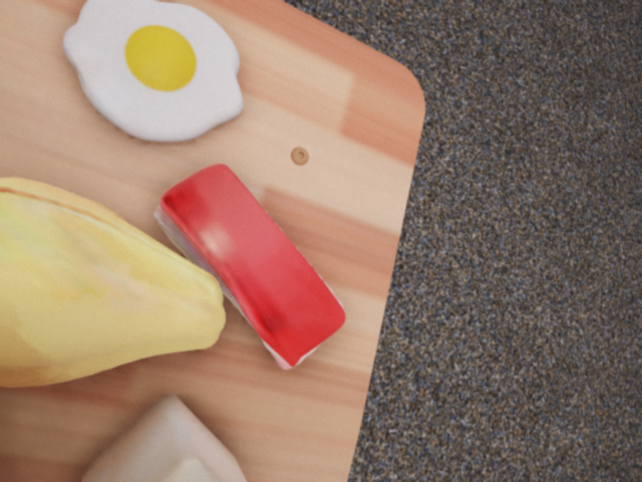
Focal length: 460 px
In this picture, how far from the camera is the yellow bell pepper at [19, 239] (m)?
0.103 metres.
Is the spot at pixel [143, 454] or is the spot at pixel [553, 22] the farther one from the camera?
The spot at pixel [553, 22].
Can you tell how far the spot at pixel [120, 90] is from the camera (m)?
0.154 metres.
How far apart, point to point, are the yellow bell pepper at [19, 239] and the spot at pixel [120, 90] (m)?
0.071 metres.
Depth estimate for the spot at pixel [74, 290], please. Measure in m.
0.107 metres.
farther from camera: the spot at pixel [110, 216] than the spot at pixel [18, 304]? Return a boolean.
True
